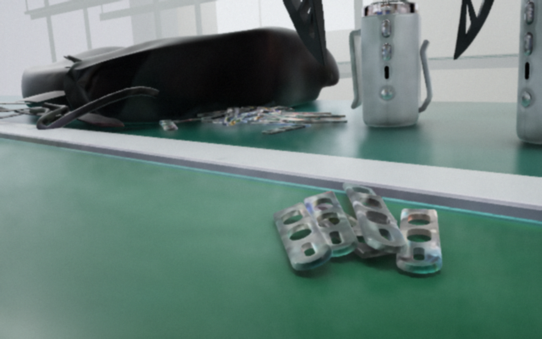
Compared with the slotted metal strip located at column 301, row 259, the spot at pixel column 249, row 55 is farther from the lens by 34.9 cm.
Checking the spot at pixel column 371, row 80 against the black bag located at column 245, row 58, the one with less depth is the spot at pixel column 371, row 80.
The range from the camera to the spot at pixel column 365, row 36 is 35.3 cm.
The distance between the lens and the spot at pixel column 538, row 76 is 25.8 cm.
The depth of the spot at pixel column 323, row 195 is 16.8 cm.
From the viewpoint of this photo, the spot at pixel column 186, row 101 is 45.0 cm away.
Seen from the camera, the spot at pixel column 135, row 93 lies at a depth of 41.9 cm.
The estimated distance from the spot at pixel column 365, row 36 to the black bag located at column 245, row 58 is 14.5 cm.
